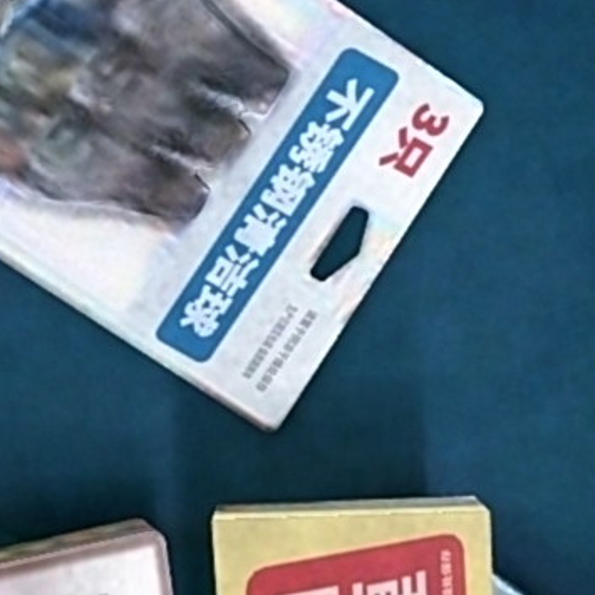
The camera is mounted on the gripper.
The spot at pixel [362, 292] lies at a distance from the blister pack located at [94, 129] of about 9.9 centimeters.
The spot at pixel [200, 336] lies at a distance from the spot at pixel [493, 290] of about 9.6 centimeters.
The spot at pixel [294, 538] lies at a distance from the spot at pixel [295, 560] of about 0.6 centimeters.
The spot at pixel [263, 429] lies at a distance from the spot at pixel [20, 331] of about 8.5 centimeters.
